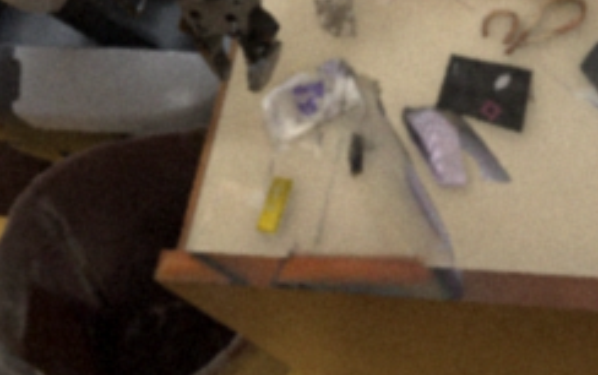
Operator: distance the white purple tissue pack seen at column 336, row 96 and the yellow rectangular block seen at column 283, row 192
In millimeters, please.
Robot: About 128 mm.
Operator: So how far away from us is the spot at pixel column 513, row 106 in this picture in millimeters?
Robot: About 649 mm.
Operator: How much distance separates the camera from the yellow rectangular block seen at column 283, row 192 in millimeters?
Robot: About 673 mm.
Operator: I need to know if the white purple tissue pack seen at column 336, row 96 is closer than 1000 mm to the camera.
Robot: Yes.
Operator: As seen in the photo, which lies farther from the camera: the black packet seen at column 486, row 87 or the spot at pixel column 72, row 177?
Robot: The spot at pixel column 72, row 177.
